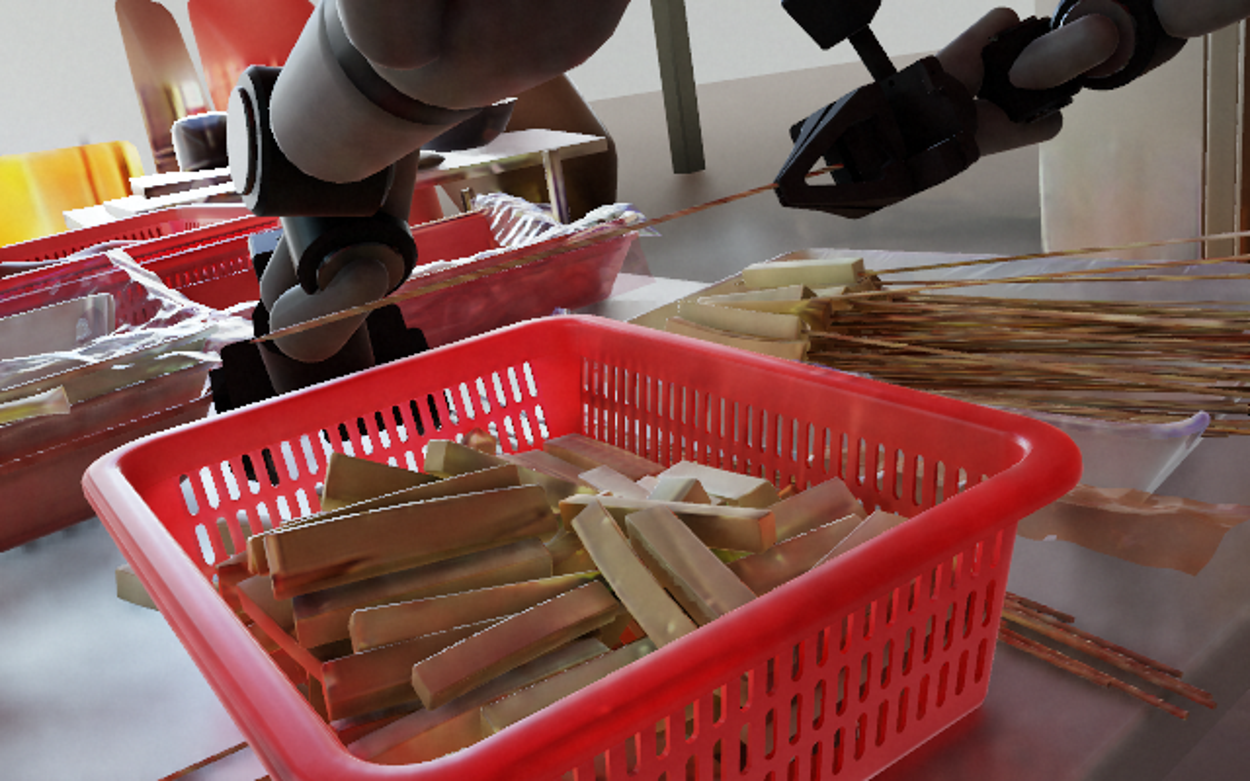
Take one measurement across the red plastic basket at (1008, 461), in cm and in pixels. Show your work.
Physical size ≈ 31.3 cm
Opposite edges: (117, 547), (1013, 547)
Apparent size = 1013 − 117 = 896 px
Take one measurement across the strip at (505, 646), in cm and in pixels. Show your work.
Physical size ≈ 7.3 cm
Opposite edges: (416, 691), (611, 594)
Apparent size = √((611 − 416)² + (691 − 594)²) = 218 px
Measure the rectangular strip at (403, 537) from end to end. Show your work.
Physical size ≈ 10.0 cm
Opposite edges: (269, 567), (550, 506)
Apparent size = √((550 − 269)² + (567 − 506)²) = 288 px
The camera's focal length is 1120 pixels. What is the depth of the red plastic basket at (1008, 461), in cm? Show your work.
Distance from the camera = focal length × physical size ÷ apparent size = 1120 × 31.3 ÷ 896 = 39.1 cm
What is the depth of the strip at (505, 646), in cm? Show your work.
Distance from the camera = focal length × physical size ÷ apparent size = 1120 × 7.3 ÷ 218 = 37.5 cm
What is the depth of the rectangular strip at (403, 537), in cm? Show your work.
Distance from the camera = focal length × physical size ÷ apparent size = 1120 × 10.0 ÷ 288 = 38.9 cm
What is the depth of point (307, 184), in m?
0.47
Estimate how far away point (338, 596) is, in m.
0.38
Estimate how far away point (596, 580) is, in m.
0.38
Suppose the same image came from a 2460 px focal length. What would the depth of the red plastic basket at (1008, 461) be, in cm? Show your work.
Distance from the camera = focal length × physical size ÷ apparent size = 2460 × 31.3 ÷ 896 = 85.9 cm
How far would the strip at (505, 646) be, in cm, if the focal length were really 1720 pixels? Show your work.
Distance from the camera = focal length × physical size ÷ apparent size = 1720 × 7.3 ÷ 218 = 57.6 cm
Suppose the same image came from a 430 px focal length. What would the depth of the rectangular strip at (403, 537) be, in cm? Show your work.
Distance from the camera = focal length × physical size ÷ apparent size = 430 × 10.0 ÷ 288 = 14.9 cm
